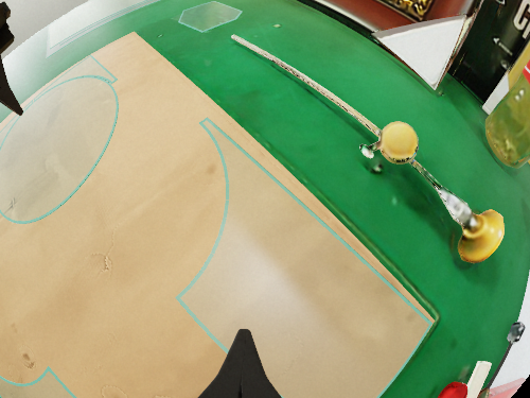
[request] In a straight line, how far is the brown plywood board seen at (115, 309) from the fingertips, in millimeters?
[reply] 88 mm.
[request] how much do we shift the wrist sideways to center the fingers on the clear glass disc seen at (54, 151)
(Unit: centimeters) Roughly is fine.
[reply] 18 cm left.
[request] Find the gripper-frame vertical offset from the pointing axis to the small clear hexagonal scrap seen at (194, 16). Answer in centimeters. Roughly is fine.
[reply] 24 cm up.
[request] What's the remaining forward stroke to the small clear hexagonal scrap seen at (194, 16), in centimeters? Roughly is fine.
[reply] 27 cm.
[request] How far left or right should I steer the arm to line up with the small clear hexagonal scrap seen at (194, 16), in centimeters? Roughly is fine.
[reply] 8 cm left.
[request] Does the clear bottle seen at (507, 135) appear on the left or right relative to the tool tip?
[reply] Right.
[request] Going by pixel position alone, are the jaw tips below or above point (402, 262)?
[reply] Below.
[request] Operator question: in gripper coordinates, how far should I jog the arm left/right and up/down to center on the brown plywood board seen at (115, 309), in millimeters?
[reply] 83 mm left, 19 mm down.
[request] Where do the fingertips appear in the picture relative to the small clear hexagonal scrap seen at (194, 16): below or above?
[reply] Below.
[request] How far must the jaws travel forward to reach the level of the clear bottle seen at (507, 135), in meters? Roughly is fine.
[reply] 0.10 m.
